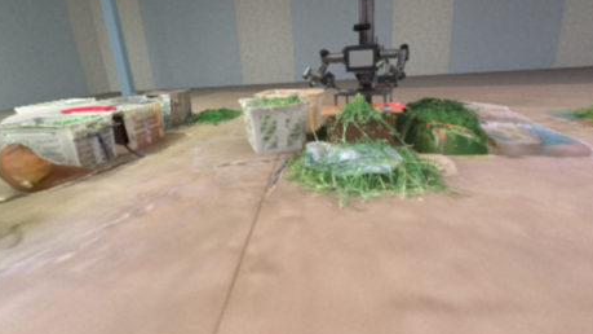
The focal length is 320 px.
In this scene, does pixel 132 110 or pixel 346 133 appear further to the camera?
pixel 132 110

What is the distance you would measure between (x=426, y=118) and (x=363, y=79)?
3.402ft

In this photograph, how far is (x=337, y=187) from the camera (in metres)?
1.69

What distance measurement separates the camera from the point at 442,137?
2146 millimetres

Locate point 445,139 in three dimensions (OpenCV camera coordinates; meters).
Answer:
(1.002, -0.188, 2.137)

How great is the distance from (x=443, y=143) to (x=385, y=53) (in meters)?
1.13

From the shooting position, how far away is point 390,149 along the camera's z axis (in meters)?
1.92

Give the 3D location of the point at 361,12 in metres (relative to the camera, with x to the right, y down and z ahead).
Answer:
(0.615, -1.466, 3.020)

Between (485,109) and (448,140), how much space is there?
0.60m

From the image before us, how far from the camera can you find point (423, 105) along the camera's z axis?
2.96 m

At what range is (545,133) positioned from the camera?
2.10 meters

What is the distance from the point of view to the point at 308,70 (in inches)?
105.85

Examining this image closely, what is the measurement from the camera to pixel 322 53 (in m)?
3.04

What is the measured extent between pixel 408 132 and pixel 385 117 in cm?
35.7

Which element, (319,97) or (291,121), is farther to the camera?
(319,97)

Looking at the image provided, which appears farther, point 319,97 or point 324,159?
point 319,97

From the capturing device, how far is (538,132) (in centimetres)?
211.0
